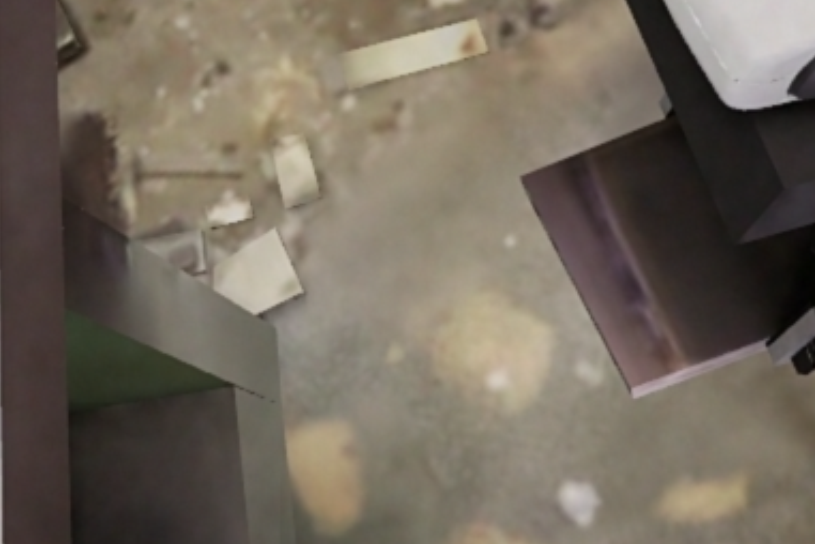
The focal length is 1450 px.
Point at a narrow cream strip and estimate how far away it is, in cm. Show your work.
Position in the image: (379, 65)
Endpoints: (342, 72), (483, 35)
Size in pixels = √((483 − 342)² + (72 − 35)²) = 146 px
Actual size ≈ 13.3 cm
Depth = focal length × actual size / size in pixels = 1450 × 13.3 / 146 = 132.1 cm
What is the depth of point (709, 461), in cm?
116.6
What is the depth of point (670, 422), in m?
1.180
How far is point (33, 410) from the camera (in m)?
0.421
